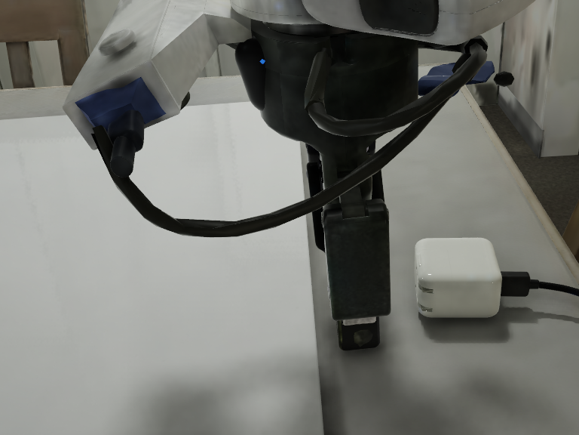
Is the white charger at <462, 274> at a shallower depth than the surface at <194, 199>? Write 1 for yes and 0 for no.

1

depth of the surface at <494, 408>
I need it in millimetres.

311

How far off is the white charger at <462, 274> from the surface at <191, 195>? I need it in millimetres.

229

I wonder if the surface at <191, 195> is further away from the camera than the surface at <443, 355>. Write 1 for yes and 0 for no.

1

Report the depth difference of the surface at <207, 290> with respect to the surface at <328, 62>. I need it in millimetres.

142

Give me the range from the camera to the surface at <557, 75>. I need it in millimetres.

2056

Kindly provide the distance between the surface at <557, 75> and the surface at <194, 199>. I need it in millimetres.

1852

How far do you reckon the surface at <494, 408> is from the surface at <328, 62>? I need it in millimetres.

178

